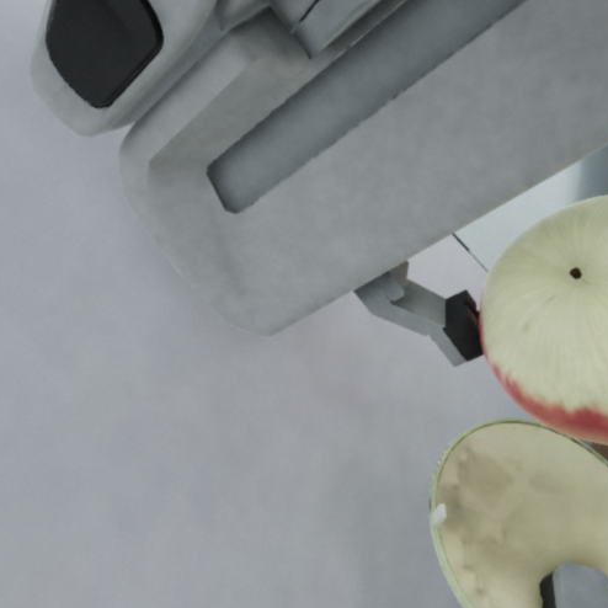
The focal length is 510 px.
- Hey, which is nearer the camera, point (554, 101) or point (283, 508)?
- Point (554, 101) is nearer the lens.
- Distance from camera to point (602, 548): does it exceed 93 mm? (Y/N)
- Y
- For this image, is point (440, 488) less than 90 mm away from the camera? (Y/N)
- N
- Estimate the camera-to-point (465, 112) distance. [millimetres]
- 118 mm, roughly.
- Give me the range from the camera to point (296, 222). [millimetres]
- 144 mm.
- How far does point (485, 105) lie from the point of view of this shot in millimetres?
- About 116 mm from the camera.
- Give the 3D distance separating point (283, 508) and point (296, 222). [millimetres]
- Looks like 142 mm.
